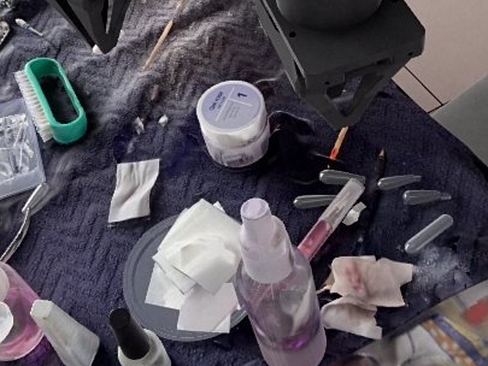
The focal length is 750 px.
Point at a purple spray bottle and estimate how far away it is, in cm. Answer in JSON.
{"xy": [289, 335], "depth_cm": 42.9}
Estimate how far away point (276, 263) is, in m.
0.393
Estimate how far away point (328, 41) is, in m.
0.381
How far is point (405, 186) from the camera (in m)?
0.540
